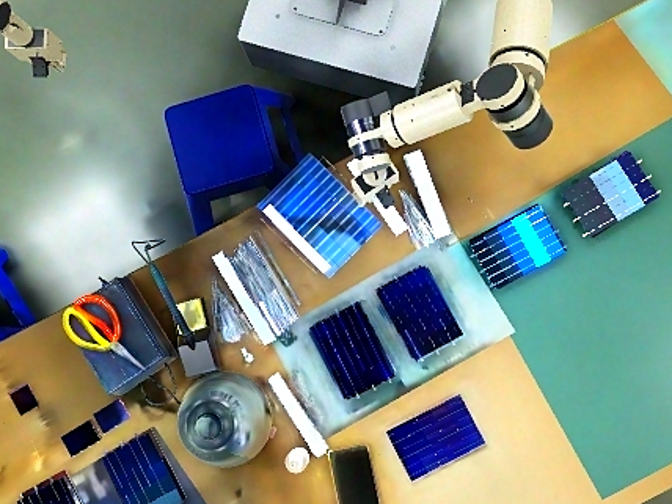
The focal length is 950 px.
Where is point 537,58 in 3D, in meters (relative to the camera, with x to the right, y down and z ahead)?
(0.331, -0.317, 1.570)

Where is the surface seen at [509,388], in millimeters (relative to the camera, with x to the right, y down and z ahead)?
(352, 277, 1951)

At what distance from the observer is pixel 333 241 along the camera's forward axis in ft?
6.553

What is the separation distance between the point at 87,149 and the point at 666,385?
5.763 feet

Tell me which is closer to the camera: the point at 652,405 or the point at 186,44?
the point at 652,405

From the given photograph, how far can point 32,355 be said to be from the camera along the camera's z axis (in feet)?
6.605

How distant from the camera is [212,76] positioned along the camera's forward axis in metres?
2.821

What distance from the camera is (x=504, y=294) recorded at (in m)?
1.969

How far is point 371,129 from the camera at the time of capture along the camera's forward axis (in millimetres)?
1623

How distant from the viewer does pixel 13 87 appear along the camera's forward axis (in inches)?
112.34

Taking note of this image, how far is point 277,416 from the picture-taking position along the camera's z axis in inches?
77.64

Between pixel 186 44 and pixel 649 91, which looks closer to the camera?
pixel 649 91

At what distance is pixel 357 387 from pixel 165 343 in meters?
0.403

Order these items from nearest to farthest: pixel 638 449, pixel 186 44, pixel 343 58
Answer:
1. pixel 638 449
2. pixel 343 58
3. pixel 186 44

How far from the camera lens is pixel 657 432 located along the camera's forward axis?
1.926m

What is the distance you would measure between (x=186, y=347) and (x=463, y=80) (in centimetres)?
127.9

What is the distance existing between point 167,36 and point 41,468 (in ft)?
4.571
